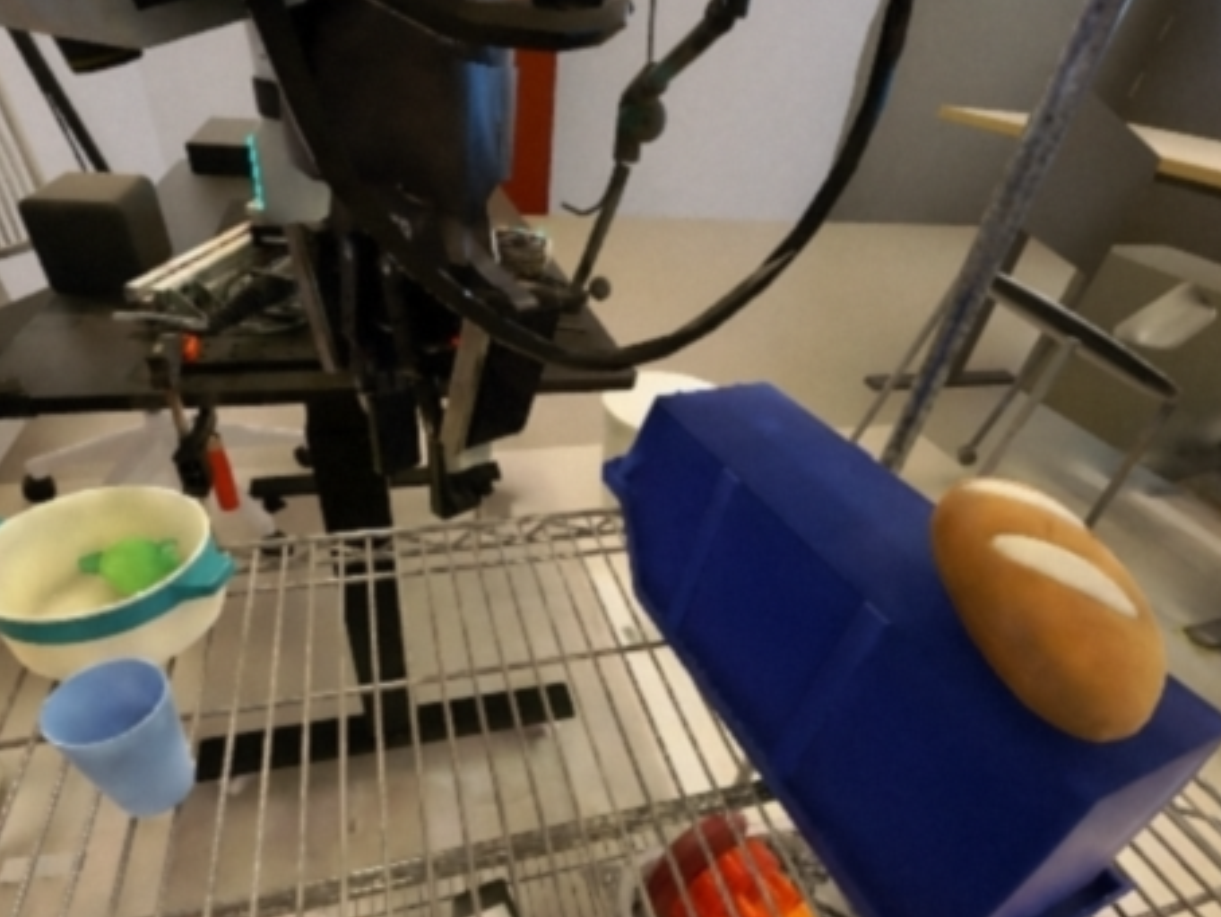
### Measure longest side of the bread loaf at pixel (1077, 670). Round it. Tell me briefly.
About 12 cm.

### What does the bread loaf at pixel (1077, 670) measure across? Round it. Tell me briefly.
I'd say 6 cm.

### From end to end, how long is the light blue cup? Round it. Tell me briefly.
I'd guess 8 cm.

